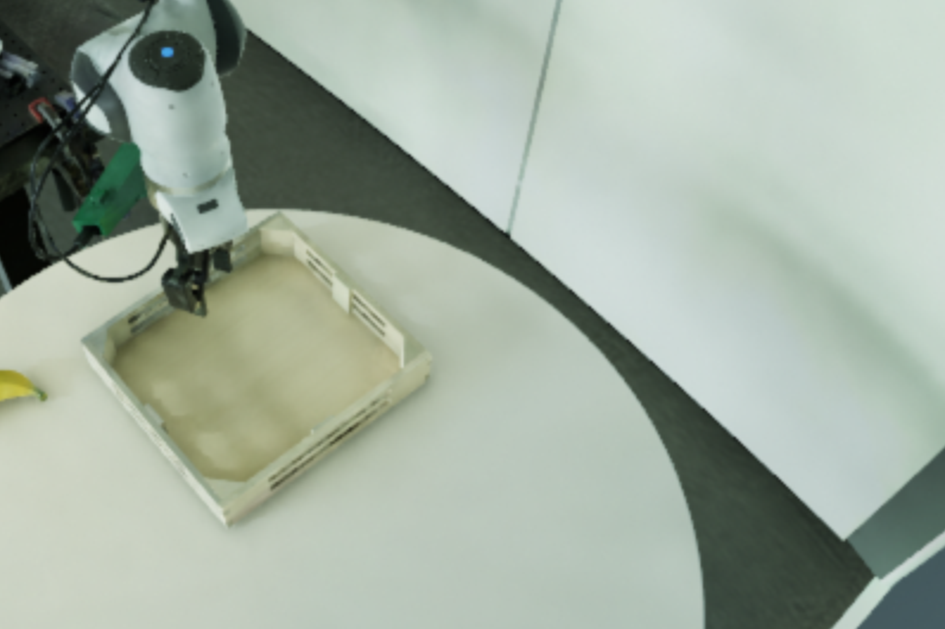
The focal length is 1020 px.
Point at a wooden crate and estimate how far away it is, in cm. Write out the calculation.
Position in the image: (300, 378)
Endpoints: (150, 436), (358, 282)
Span in the image = √((358 - 150)² + (436 - 282)²) = 259 px
Actual span ≈ 30.6 cm
Depth = focal length × actual span / span in the image = 1020 × 30.6 / 259 = 120.5 cm
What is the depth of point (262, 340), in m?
1.213
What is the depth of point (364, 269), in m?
1.270
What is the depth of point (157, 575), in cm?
108.0
